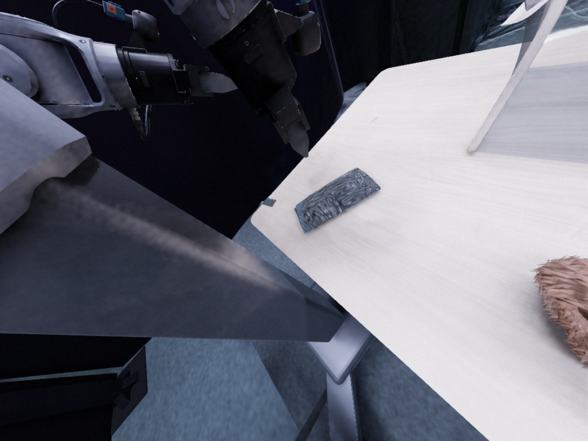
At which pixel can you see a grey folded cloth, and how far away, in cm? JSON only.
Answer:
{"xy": [321, 208], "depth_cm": 33.9}

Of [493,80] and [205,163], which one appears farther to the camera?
[205,163]

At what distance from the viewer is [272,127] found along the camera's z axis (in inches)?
48.95

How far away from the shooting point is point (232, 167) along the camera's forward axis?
1215mm

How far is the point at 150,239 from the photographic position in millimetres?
133

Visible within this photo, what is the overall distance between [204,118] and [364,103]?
91.4cm

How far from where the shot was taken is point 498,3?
104.9 centimetres

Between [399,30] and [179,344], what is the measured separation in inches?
102.26

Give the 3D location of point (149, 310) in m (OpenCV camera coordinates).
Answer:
(-0.127, 0.079, 0.153)

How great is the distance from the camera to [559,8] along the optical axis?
16.7cm

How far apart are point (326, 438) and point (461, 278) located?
2.639ft

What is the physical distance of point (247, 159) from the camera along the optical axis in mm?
1238

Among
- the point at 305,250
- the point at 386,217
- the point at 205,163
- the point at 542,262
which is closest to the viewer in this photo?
the point at 542,262

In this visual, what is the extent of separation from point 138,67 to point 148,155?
2.881 ft

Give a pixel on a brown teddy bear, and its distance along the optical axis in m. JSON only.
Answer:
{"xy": [560, 281], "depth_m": 0.135}

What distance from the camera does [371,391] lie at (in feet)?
2.020

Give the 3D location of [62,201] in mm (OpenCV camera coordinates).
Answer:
(-130, -10, 98)

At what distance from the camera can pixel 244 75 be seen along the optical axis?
0.576 ft

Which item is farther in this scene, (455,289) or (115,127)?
(115,127)
